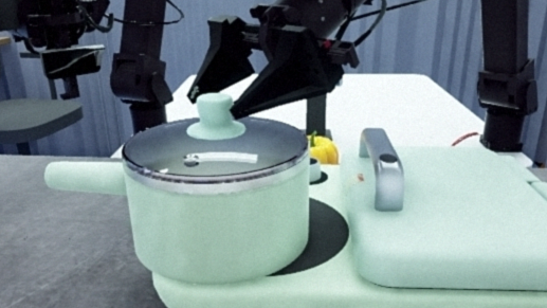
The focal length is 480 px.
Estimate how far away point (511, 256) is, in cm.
35.8
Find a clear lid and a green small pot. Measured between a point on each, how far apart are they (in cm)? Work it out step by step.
Clear lid: at (179, 143), depth ≈ 38.3 cm
Green small pot: at (188, 251), depth ≈ 36.5 cm
Difference in the image plane ≈ 8.4 cm
Depth difference = 38.3 - 36.5 = 1.8 cm
Total distance = sqrt(difference in the image plane^2 + depth difference^2) = sqrt(8.4^2 + 1.8^2) = 8.6 cm
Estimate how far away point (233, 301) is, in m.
0.371
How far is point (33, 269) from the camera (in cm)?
49.3
